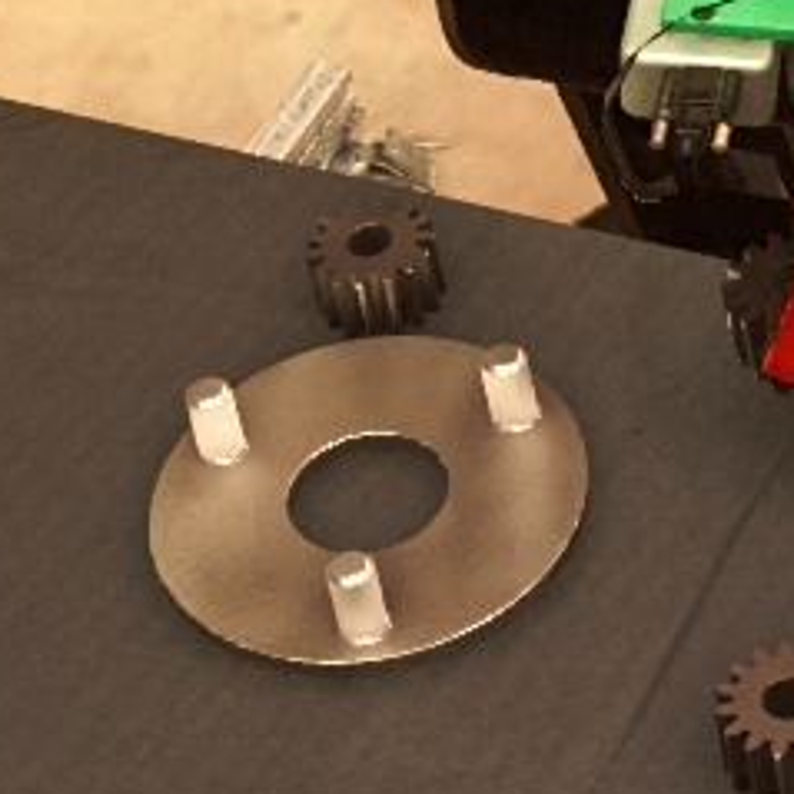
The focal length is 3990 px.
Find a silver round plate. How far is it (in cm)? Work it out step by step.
Position in the image: (490, 430)
Opposite edges: (149, 506), (591, 506)
Size in pixels = 591 − 149 = 442 px
Real size ≈ 13.9 cm
Distance from the camera = focal length × real size / size in pixels = 3990 × 13.9 / 442 = 125.5 cm
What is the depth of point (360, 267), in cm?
128.0
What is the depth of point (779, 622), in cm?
117.5
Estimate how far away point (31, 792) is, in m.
1.17
